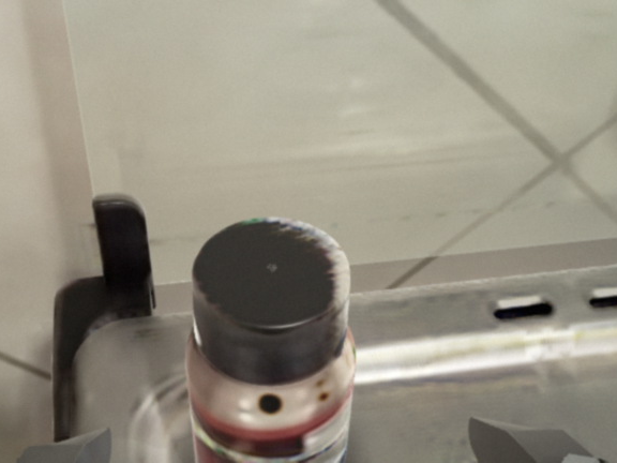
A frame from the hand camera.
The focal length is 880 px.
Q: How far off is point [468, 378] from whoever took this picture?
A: I'd estimate 0.343m.
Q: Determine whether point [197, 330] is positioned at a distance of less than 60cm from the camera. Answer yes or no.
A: yes
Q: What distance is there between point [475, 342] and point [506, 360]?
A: Straight line: 0.014m.
